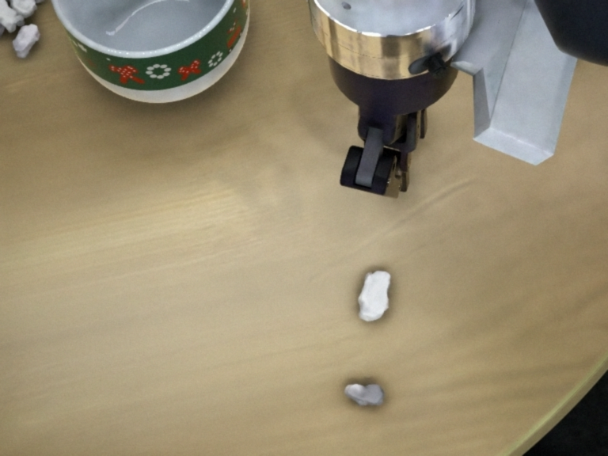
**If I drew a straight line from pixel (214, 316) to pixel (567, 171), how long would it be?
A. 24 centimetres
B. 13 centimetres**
A

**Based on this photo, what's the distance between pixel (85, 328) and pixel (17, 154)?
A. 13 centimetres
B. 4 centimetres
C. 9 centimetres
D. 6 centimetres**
A

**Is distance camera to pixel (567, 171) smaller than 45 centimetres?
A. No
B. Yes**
A

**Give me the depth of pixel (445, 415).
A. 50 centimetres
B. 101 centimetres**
B

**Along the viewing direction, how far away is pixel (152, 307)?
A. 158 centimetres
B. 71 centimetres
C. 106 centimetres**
C

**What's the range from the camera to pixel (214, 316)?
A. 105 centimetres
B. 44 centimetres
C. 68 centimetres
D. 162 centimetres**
A

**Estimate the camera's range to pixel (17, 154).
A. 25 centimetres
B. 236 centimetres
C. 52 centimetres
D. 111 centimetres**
D

